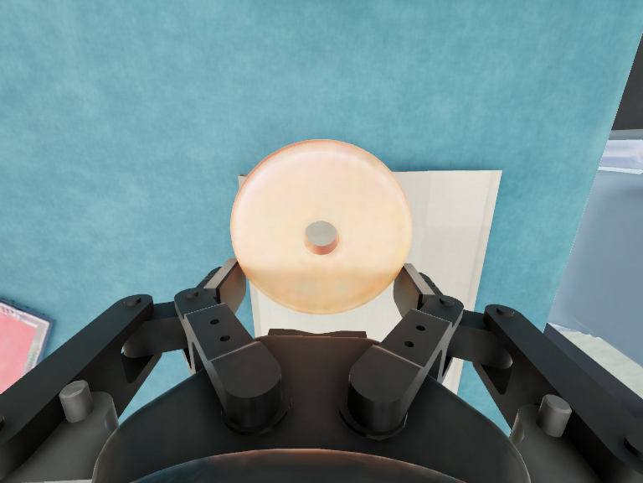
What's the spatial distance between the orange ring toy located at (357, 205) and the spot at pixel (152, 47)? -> ~21.0 cm.
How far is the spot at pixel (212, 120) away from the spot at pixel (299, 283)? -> ~16.7 cm.
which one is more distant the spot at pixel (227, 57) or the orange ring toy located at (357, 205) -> The spot at pixel (227, 57).
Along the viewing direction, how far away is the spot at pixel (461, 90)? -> ~21.5 cm.
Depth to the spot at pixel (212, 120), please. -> ~22.4 cm.
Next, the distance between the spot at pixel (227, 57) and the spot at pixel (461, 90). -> ~18.3 cm.
